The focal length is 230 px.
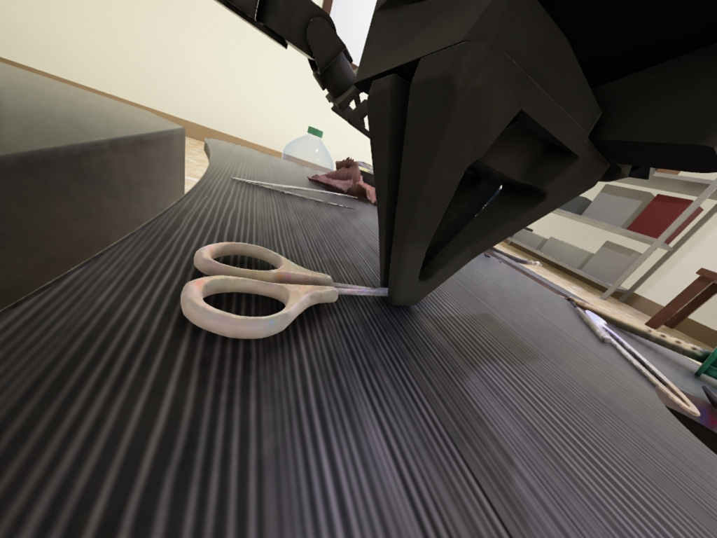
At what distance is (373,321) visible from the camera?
8.6 cm

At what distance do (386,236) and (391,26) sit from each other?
6.7 centimetres

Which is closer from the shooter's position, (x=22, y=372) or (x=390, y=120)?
(x=22, y=372)

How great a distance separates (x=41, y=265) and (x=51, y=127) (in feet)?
0.33

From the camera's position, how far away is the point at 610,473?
0.06 meters

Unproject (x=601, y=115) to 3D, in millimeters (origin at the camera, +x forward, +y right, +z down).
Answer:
(61, 65, -41)

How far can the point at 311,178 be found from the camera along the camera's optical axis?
301mm

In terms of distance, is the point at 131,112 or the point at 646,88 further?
the point at 131,112

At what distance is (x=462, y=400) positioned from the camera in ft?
0.22

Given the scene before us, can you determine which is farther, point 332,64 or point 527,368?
point 332,64

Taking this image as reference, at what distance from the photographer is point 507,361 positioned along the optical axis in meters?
0.09

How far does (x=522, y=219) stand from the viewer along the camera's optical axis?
79 mm

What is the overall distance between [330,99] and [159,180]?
12.90 inches

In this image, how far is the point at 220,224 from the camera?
0.367 ft

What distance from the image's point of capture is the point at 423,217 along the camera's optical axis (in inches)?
2.69

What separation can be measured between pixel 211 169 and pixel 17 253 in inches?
4.79

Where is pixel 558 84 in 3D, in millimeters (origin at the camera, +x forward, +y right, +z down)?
(50, 44, -40)
